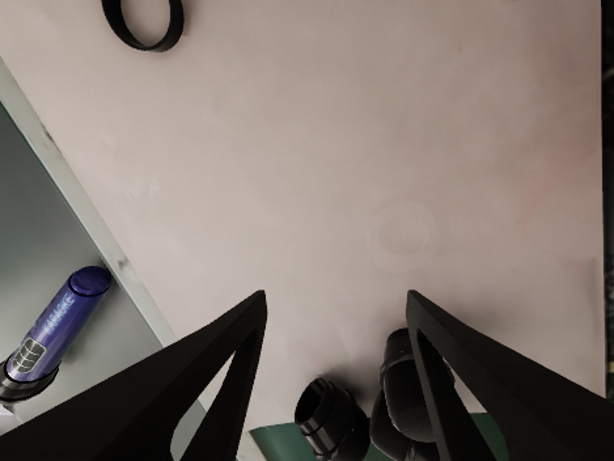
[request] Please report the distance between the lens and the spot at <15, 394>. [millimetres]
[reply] 310
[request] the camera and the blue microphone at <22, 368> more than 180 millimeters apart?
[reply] Yes
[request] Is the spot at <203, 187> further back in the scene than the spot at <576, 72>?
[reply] Yes
